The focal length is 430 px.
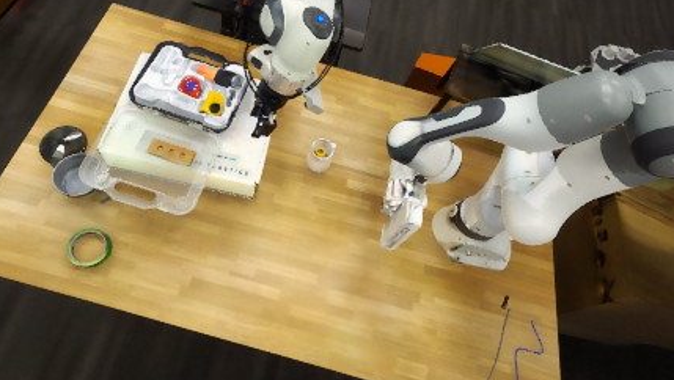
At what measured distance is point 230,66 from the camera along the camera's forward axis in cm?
116.1

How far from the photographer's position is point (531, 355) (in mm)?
1229

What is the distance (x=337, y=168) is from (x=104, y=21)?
0.914 m

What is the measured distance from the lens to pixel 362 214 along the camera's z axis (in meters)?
1.269

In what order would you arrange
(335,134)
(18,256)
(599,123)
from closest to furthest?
(599,123) → (18,256) → (335,134)

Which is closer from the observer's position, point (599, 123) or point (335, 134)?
point (599, 123)

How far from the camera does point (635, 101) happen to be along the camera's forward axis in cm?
69.6

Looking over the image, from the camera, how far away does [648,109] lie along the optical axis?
27.23 inches

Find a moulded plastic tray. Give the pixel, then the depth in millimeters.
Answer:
(148, 91), 1096 millimeters

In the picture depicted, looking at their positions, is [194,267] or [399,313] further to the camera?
[399,313]

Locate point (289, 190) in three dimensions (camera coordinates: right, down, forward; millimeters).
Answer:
(-137, 2, 1245)

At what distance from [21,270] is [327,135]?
34.99 inches

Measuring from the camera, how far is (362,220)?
1.262 meters

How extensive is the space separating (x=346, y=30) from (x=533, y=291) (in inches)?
38.58

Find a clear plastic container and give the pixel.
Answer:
[173,181]

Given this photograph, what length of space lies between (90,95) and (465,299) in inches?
48.37

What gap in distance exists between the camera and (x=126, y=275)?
105.8cm

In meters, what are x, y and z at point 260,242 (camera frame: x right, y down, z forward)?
(-0.209, 0.141, 1.168)

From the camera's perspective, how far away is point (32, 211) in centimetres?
105.7
